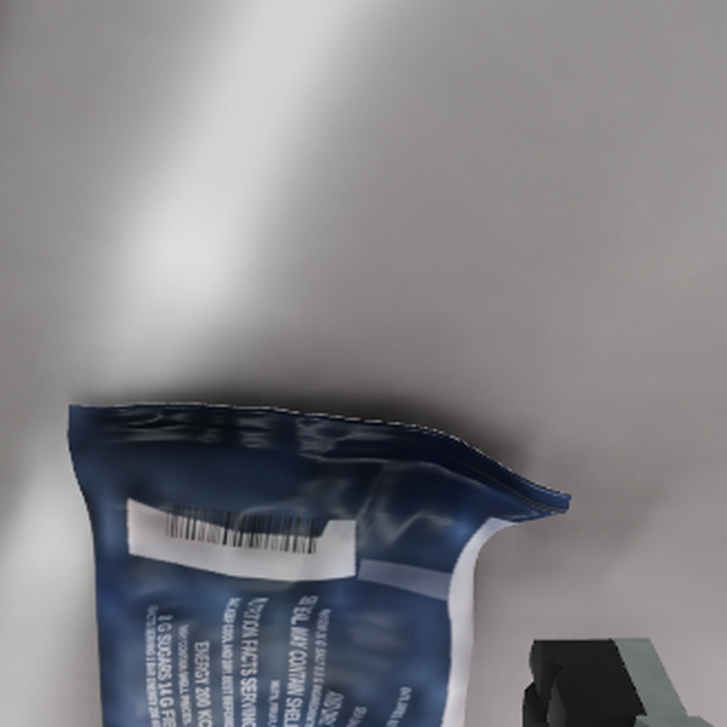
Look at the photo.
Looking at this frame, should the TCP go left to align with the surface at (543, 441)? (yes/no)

no

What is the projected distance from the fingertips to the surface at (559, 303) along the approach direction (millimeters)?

around 23 mm

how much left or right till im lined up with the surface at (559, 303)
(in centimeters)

right: 4.3 cm

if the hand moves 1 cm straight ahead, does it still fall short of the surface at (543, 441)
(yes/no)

yes

